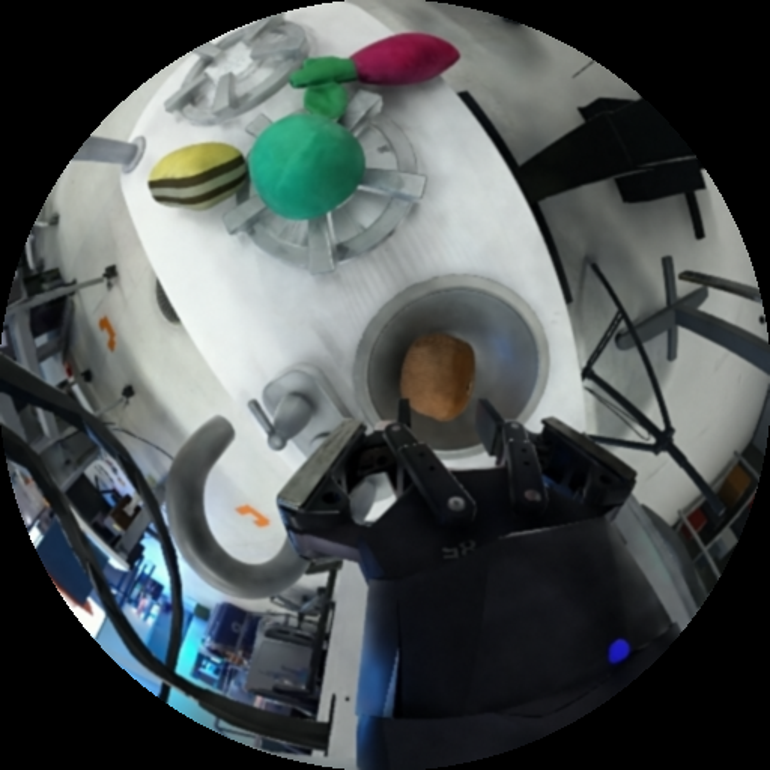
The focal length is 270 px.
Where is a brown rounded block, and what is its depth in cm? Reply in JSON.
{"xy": [445, 376], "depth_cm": 19.2}
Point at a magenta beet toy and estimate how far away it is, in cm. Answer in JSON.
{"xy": [331, 101], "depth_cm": 9.4}
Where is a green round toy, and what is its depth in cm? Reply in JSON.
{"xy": [292, 173], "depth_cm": 8.7}
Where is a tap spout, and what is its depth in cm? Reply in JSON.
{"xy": [191, 534], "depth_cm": 7.8}
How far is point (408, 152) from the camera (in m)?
0.126
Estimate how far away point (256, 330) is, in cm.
19.7
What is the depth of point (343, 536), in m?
0.074
